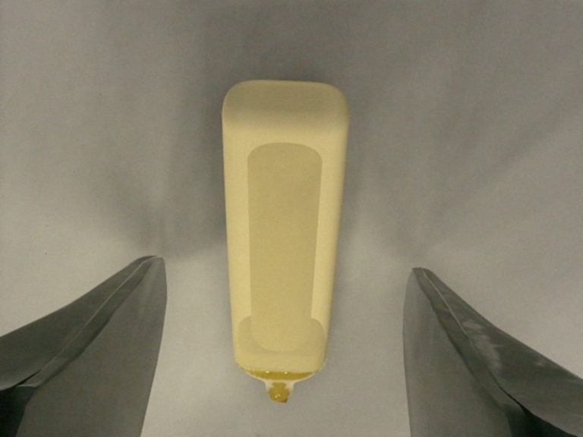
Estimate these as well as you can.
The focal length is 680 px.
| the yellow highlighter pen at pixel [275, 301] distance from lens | 14.6 cm. |
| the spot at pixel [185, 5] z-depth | 11.2 cm. |
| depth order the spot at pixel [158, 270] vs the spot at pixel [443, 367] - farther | The spot at pixel [158, 270]. |
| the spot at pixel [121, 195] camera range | 14.5 cm. |
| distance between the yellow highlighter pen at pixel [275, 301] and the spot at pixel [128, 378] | 3.8 cm. |
